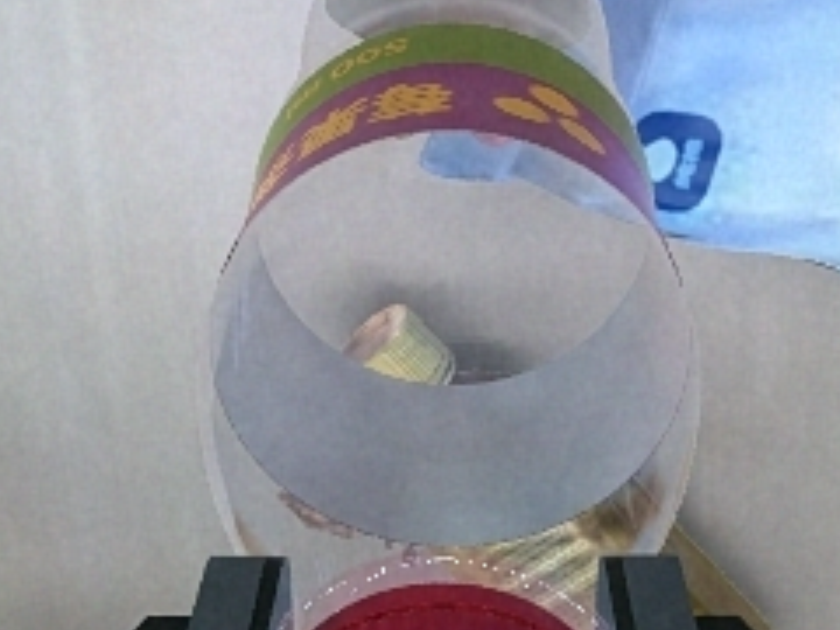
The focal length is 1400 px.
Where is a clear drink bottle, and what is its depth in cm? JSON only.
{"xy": [432, 344], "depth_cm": 13.7}
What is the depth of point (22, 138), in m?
0.467
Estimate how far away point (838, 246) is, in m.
0.397
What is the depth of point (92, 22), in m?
0.451
